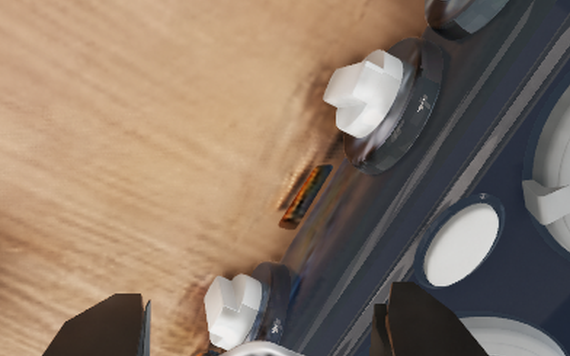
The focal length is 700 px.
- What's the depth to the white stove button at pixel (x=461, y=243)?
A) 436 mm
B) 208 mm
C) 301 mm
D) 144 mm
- B) 208 mm
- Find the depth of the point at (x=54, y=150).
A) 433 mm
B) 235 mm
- B) 235 mm
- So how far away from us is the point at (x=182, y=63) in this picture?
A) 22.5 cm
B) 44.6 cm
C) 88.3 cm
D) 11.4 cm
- A) 22.5 cm
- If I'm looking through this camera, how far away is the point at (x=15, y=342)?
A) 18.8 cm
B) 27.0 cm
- B) 27.0 cm
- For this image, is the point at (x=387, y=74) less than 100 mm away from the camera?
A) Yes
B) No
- B) No
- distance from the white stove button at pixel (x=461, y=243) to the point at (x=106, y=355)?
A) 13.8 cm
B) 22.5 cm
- A) 13.8 cm
